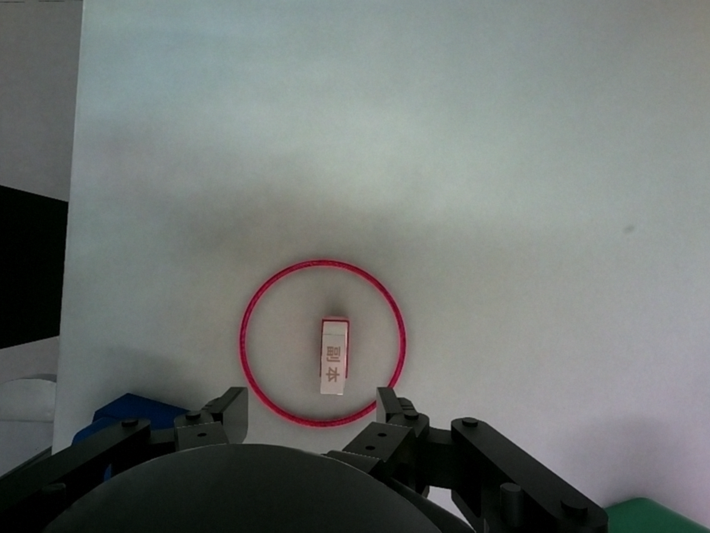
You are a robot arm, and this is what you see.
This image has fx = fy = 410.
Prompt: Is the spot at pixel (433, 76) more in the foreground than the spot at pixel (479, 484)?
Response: no

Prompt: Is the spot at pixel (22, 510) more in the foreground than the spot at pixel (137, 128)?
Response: yes

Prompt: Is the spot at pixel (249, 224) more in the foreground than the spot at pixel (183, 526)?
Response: no

